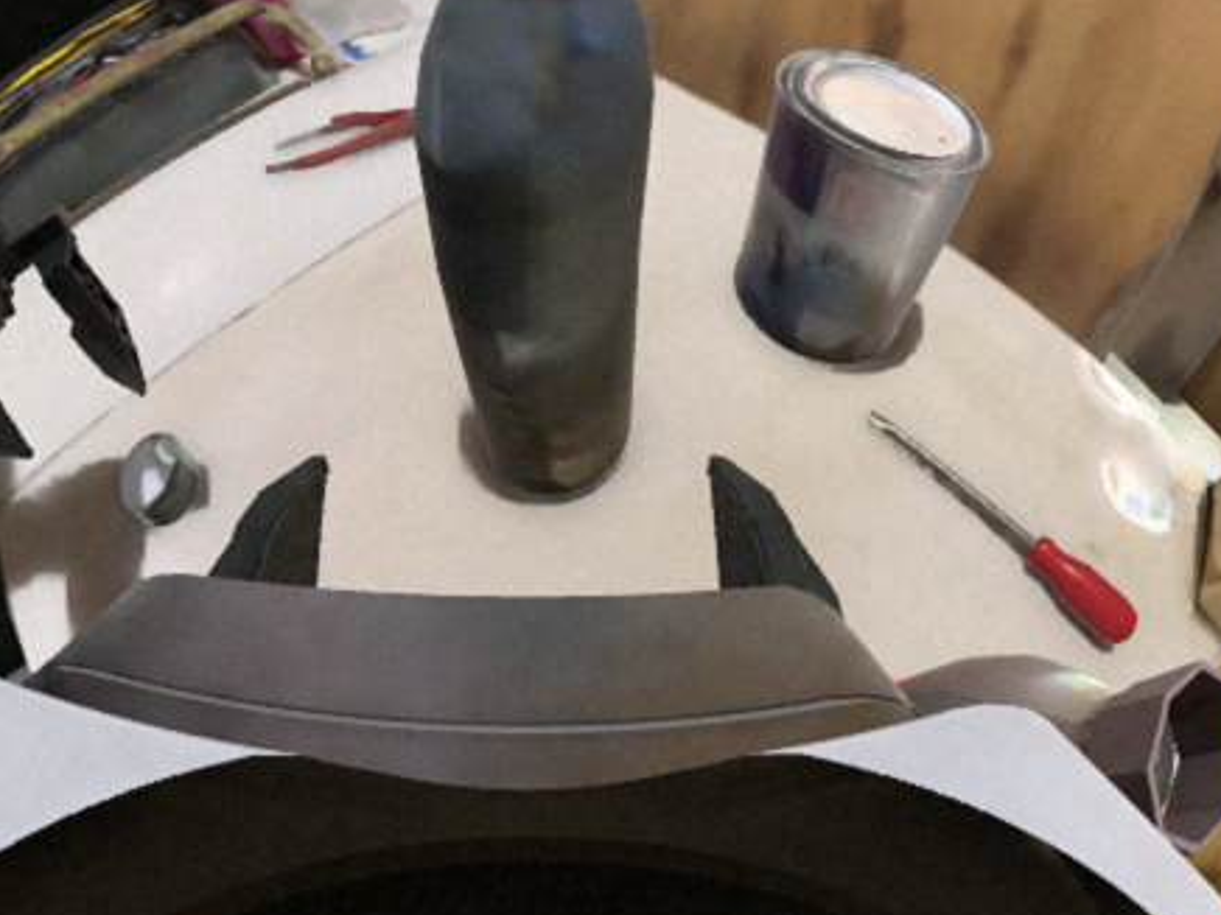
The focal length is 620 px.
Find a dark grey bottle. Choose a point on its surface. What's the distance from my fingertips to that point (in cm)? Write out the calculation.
Where the fingertips would meet: at (509, 462), depth ≈ 13.2 cm
Dark grey bottle: at (511, 270), depth ≈ 17.6 cm
Forward = object depth - fingertip depth = 17.6 - 13.2 = 4.4 cm
Right of the fingertips ≈ -0.1 cm
Down from the fingertips ≈ -4.9 cm
Total distance = √(forward² + right² + down²) = √(4.4² + (-0.1)² + (-4.9)²) = 6.6 cm
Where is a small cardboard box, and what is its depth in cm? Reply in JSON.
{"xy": [1216, 533], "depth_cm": 19.5}
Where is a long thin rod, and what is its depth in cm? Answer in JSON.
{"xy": [217, 18], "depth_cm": 45.3}
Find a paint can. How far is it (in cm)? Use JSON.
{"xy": [849, 289], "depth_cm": 26.8}
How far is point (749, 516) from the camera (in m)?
0.105
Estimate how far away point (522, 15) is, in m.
0.130
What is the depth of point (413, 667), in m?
0.022
